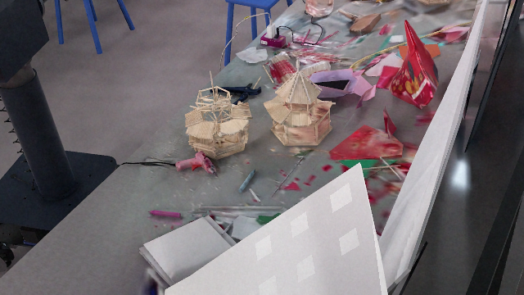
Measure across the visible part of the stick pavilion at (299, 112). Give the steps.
True size ≈ 23.3 cm
Opposite edges: (278, 88), (322, 139)
Apparent size = √((322 − 278)² + (139 − 88)²) = 67 px
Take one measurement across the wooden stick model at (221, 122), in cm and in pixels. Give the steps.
True size ≈ 21.2 cm
Opposite edges: (194, 106), (248, 138)
Apparent size = √((248 − 194)² + (138 − 106)²) = 63 px
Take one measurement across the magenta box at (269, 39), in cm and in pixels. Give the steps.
True size ≈ 10.7 cm
Opposite edges: (260, 38), (285, 42)
Apparent size = √((285 − 260)² + (42 − 38)²) = 25 px
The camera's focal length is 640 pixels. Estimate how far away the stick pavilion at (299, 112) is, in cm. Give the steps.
Distance from the camera = focal length × true size / apparent size = 640 × 23.3 / 67 = 222.6 cm
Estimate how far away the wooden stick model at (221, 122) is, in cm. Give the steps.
Distance from the camera = focal length × true size / apparent size = 640 × 21.2 / 63 = 215.4 cm
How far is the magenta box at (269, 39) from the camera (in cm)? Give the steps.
Distance from the camera = focal length × true size / apparent size = 640 × 10.7 / 25 = 273.9 cm
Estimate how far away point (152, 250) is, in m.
1.814
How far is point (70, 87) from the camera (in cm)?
394.9
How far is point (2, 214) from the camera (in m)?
2.697
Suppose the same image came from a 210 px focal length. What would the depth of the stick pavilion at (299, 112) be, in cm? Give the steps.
Distance from the camera = focal length × true size / apparent size = 210 × 23.3 / 67 = 73.0 cm
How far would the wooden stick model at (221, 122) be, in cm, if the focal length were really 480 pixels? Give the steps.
Distance from the camera = focal length × true size / apparent size = 480 × 21.2 / 63 = 161.5 cm
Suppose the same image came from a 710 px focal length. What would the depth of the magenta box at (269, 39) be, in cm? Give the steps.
Distance from the camera = focal length × true size / apparent size = 710 × 10.7 / 25 = 303.9 cm
